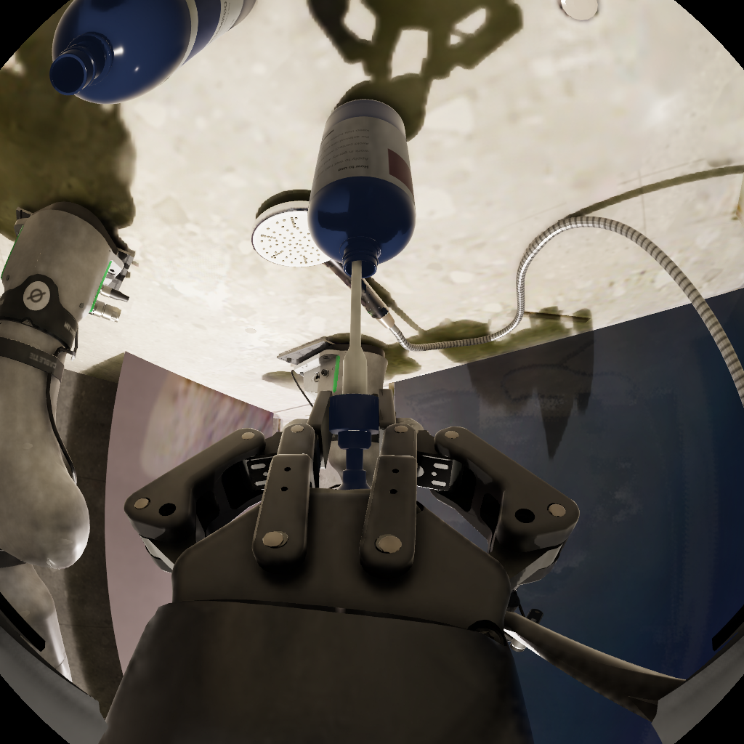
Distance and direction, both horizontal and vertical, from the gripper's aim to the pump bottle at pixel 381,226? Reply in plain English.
Slide 1.3 centimetres right and 9.2 centimetres up.

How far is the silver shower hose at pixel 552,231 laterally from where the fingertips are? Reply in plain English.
Probably 22.7 centimetres right.

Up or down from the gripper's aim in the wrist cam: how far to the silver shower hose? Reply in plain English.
Looks like 11.7 centimetres up.

